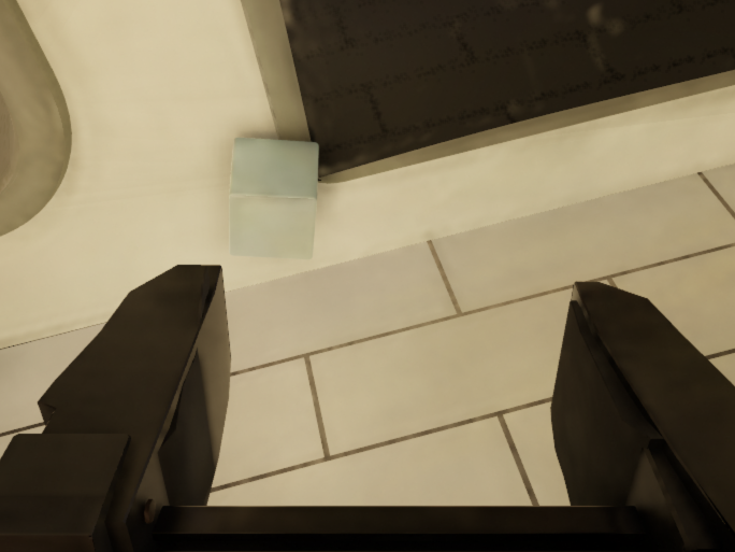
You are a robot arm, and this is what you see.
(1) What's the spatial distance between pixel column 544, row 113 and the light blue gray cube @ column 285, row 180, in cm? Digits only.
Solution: 8.2
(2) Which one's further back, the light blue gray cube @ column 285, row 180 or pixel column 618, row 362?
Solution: light blue gray cube @ column 285, row 180
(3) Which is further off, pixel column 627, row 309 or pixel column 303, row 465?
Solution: pixel column 303, row 465
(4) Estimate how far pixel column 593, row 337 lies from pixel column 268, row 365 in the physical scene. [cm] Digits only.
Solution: 14.5
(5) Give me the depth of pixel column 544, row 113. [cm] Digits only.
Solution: 22.0
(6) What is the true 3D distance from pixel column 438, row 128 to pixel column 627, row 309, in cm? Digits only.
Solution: 12.5
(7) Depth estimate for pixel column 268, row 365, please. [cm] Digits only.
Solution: 22.7
